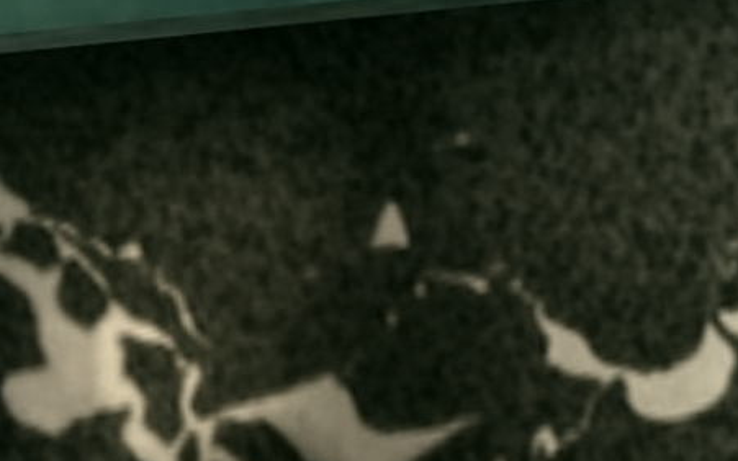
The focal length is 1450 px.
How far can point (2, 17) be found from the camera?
8.5 cm

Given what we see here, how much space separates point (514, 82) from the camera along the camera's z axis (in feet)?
0.417

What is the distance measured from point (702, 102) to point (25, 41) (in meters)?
0.064

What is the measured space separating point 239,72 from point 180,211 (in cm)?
1.3

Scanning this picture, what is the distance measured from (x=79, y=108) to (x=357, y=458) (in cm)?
3.9

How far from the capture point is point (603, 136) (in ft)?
0.418

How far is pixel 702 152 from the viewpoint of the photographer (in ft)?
0.419

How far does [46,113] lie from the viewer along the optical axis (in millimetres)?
125

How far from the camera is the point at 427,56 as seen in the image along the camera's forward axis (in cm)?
12.7

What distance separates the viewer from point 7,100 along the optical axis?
125 millimetres

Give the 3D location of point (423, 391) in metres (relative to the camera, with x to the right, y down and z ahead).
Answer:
(0.005, 0.014, 0.126)

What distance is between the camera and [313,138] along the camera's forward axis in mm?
126

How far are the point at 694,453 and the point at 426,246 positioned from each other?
0.097ft

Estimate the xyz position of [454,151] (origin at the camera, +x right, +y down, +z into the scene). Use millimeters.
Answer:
(7, -7, 127)

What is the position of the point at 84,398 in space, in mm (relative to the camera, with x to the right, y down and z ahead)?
(-25, 15, 124)

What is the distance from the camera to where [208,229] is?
0.125 meters

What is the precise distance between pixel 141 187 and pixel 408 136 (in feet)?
0.078

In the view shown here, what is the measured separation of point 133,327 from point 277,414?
15 mm
